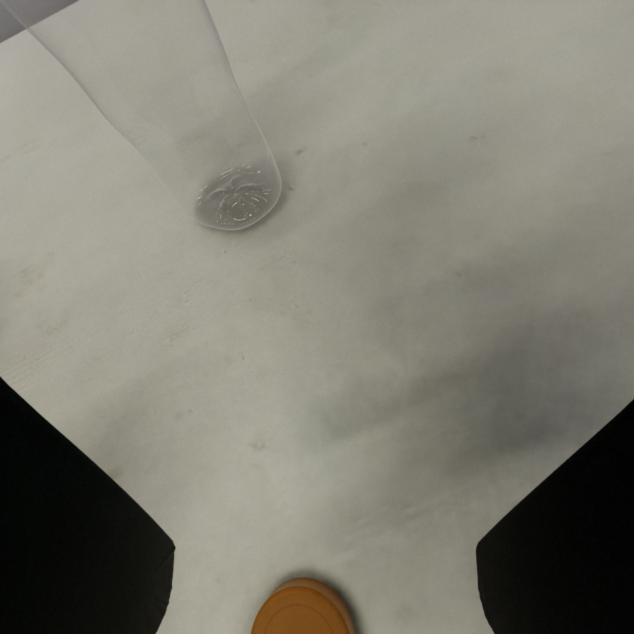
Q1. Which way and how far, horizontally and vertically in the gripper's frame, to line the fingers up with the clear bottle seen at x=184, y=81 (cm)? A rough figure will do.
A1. Shift 5 cm to the left and 14 cm up.

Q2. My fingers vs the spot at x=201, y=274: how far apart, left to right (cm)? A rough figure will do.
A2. Around 7 cm to the left.

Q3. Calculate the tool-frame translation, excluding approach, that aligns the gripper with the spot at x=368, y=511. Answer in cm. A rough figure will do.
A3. The sideways and vertical offset from the gripper's axis to the spot at x=368, y=511 is 2 cm to the right and 3 cm down.

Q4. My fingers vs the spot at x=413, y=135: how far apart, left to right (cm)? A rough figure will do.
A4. Around 6 cm to the right.

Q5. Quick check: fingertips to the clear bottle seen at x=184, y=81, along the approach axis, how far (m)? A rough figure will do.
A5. 0.05 m forward.

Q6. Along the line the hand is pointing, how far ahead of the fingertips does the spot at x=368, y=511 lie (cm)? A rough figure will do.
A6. Looks like 7 cm.

